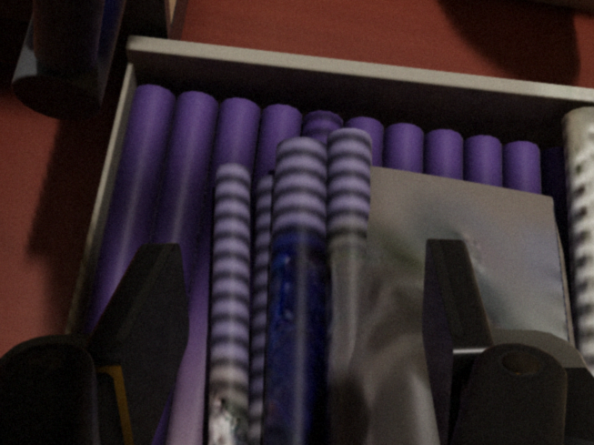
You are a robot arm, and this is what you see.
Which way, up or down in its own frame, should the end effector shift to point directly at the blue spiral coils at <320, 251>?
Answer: Down
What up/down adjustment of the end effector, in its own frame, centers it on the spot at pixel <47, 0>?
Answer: Up by 4.9 centimeters
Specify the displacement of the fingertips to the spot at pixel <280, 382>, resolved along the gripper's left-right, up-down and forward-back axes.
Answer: Left by 1.0 centimeters / down by 4.9 centimeters / forward by 3.2 centimeters
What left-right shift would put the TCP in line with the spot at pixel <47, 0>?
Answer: Left by 5.1 centimeters
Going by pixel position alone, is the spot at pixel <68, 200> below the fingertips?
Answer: No
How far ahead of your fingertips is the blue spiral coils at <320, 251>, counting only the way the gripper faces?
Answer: ~6.2 centimeters
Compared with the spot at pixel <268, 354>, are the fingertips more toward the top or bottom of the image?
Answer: Top
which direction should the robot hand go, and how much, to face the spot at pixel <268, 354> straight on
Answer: Left by 1.3 centimeters / down by 4.6 centimeters
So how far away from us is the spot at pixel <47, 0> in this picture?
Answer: ~13.9 centimeters
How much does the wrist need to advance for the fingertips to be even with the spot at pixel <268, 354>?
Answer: ~4.0 centimeters
